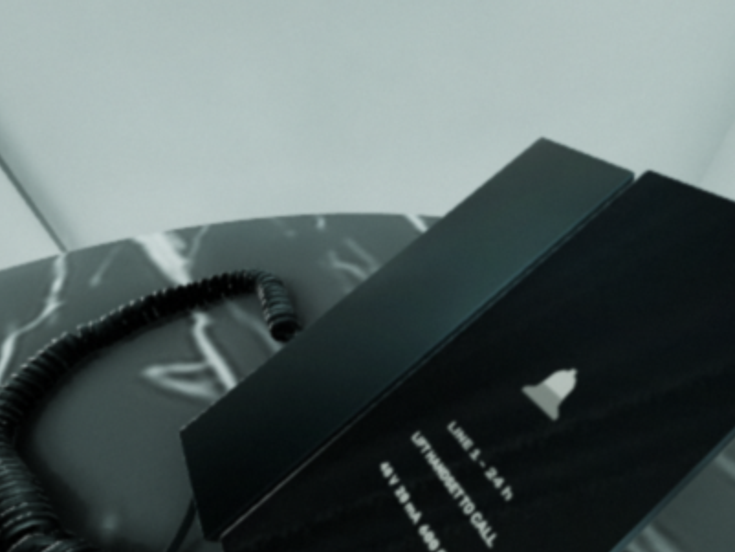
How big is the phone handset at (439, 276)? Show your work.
Physical size ≈ 18.9 cm
Opposite edges: (192, 492), (583, 152)
Size in pixels = √((583 - 192)² + (492 - 152)²) = 518 px
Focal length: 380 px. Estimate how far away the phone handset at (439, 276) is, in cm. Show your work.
Distance = focal length × physical size / size in pixels = 380 × 18.9 / 518 = 13.9 cm
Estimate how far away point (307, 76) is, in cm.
43.6
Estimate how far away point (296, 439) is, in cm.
12.6
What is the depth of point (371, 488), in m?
0.111
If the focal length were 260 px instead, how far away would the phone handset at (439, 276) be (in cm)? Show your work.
Distance = focal length × physical size / size in pixels = 260 × 18.9 / 518 = 9.5 cm
